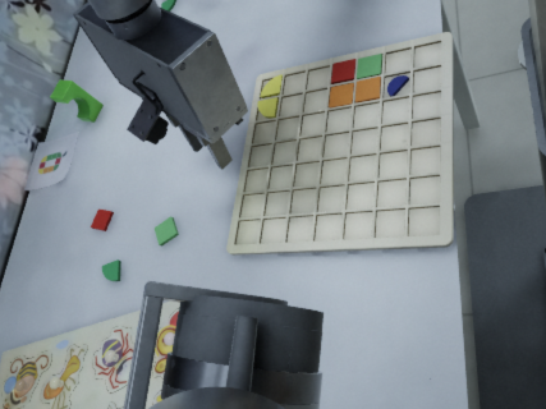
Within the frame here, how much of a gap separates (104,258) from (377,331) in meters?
0.35

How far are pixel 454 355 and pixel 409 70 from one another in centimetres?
27.5

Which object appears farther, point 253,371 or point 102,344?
point 102,344

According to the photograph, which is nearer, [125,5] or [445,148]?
[125,5]

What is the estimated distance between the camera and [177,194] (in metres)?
0.61

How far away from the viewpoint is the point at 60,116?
80.4cm

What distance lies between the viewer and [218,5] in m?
0.73

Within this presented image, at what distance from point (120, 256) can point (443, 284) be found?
1.209 ft

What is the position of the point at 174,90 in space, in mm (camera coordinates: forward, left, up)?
(404, 76, 88)

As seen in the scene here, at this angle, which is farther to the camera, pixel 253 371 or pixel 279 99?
pixel 279 99

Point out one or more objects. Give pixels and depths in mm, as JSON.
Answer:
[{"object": "green square tile", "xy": [165, 229], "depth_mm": 594}, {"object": "orange square tile", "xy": [338, 100], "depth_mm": 548}, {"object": "wooden grid board", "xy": [368, 183], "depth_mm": 495}, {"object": "wooden puzzle board", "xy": [58, 345], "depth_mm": 597}, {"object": "red square tile", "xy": [339, 68], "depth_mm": 565}, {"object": "white pattern card", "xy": [59, 161], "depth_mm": 755}]

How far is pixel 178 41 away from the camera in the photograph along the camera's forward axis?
0.39 meters

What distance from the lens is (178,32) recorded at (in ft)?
1.30

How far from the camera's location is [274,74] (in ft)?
2.00

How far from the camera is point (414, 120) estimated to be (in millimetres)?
496

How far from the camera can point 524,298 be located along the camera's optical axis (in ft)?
3.46

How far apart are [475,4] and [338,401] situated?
1.33 m

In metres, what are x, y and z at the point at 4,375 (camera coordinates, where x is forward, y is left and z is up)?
(0.619, 0.317, -0.201)
